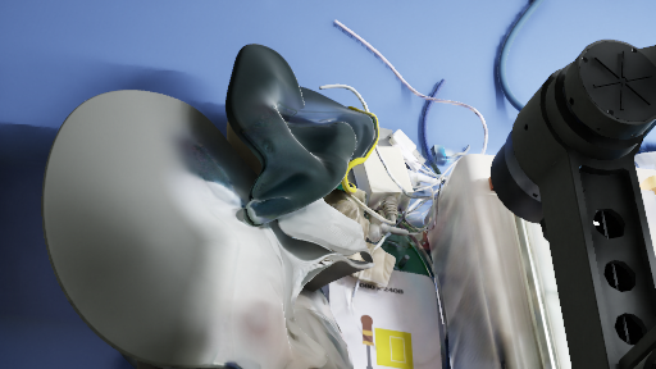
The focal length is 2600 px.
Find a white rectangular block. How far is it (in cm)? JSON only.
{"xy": [393, 142], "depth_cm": 207.2}
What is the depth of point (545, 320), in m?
1.910
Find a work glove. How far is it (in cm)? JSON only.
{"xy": [329, 109], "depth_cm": 201.5}
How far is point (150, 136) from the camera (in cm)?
192.2
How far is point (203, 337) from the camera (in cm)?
178.7
